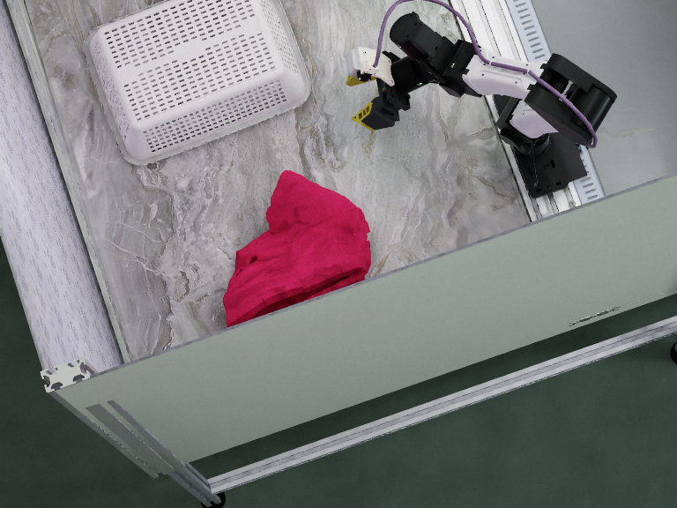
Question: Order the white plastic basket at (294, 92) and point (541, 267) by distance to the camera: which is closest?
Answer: Point (541, 267)

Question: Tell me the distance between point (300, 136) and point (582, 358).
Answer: 2.7 ft

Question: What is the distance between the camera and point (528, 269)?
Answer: 11.1 ft

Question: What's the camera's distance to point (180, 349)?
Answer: 10.1 ft

